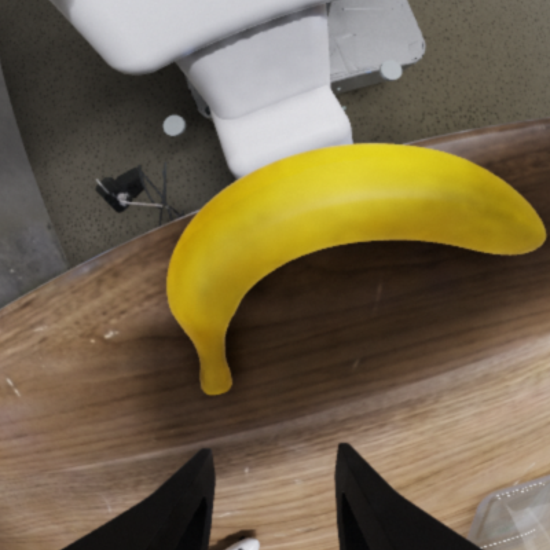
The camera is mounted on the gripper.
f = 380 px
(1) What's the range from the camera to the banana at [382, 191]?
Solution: Roughly 113 mm from the viewpoint.
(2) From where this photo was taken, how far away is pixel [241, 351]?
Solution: About 168 mm from the camera.
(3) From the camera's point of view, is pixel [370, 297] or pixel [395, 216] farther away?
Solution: I think pixel [370, 297].
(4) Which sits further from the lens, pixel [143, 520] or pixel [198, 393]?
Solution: Farther: pixel [198, 393]
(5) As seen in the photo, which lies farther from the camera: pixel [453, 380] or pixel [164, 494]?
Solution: Pixel [453, 380].
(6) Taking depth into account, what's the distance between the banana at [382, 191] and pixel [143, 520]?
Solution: Around 109 mm, point to point.
